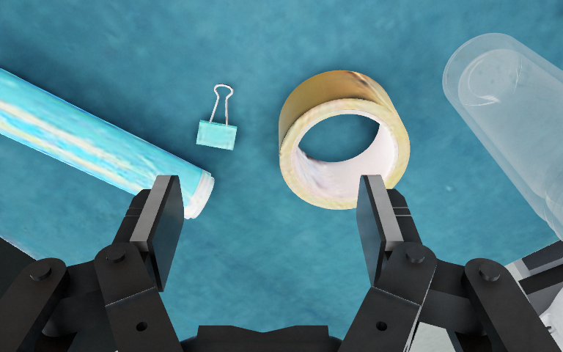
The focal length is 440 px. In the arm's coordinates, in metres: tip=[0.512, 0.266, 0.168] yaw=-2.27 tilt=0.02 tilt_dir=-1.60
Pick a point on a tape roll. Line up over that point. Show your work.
Tape roll: pixel (316, 98)
Going straight down, the gripper lands at: (272, 30)
Error right in the picture ~ 0.032 m
Error up in the picture ~ -0.037 m
Picture right, in the arm's axes = (cos(yaw), sin(yaw)) = (cos(-2.27), sin(-2.27)) = (-0.644, -0.765)
Picture up, in the arm's axes = (-sin(yaw), cos(yaw)) = (0.765, -0.644)
Move = error right * picture right + error up * picture up = 0.032 * (-0.644, -0.765) + (-0.037) * (0.765, -0.644) = (-0.049, -0.001) m
New position = tip + move = (0.512, 0.266) + (-0.049, -0.001) = (0.463, 0.265) m
Distance to move = sqrt((-0.049)**2 + (-0.001)**2) = 0.049 m
Lined up before the move (within 0.02 m)? 0.049 >= 0.02, so no
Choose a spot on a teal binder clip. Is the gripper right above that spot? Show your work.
Teal binder clip: pixel (218, 135)
Going straight down, the gripper lands at: (272, 30)
Error right in the picture ~ -0.047 m
Error up in the picture ~ -0.085 m
Picture right, in the arm's axes = (cos(yaw), sin(yaw)) = (cos(-2.27), sin(-2.27)) = (-0.644, -0.765)
Picture up, in the arm's axes = (-sin(yaw), cos(yaw)) = (0.765, -0.644)
Move = error right * picture right + error up * picture up = -0.047 * (-0.644, -0.765) + (-0.085) * (0.765, -0.644) = (-0.035, 0.091) m
New position = tip + move = (0.512, 0.266) + (-0.035, 0.091) = (0.477, 0.357) m
Distance to move = sqrt((-0.035)**2 + 0.091**2) = 0.097 m
Lined up (within 0.02 m)? 0.097 >= 0.02, so no
